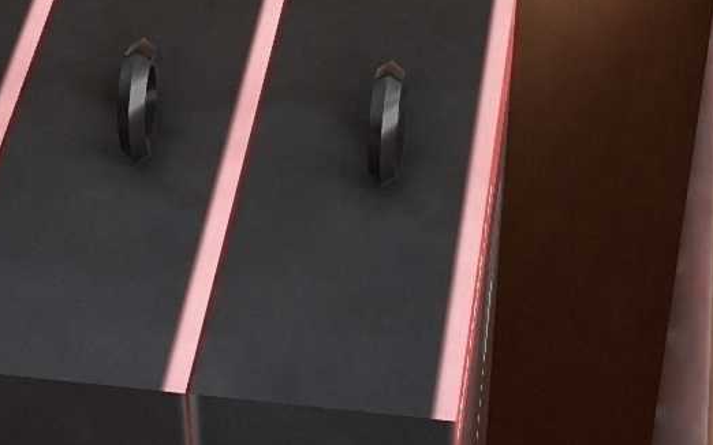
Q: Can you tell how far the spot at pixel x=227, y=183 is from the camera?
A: 0.262 metres
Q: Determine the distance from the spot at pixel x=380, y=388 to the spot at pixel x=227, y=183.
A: 0.035 metres
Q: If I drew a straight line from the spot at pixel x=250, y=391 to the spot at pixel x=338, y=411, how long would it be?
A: 0.009 metres
